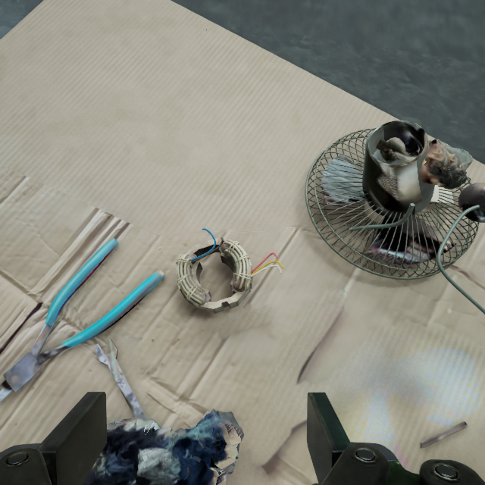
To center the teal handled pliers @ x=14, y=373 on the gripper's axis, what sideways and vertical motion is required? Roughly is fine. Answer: left by 27 cm, then down by 12 cm
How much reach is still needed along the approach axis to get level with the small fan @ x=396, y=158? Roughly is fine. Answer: 29 cm
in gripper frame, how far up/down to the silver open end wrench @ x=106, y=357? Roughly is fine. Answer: down by 10 cm
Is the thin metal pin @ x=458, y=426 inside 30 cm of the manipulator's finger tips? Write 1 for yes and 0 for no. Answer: 0
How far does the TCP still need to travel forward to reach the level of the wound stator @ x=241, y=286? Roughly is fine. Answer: 30 cm
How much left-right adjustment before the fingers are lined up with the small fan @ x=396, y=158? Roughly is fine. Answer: right by 20 cm
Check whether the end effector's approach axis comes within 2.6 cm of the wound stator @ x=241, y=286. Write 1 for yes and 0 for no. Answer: 1
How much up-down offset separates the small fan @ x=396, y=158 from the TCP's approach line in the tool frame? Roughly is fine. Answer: up by 15 cm
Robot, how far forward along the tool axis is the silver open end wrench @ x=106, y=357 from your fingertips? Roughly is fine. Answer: 31 cm
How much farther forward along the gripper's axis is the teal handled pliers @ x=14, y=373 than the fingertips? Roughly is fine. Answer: 30 cm
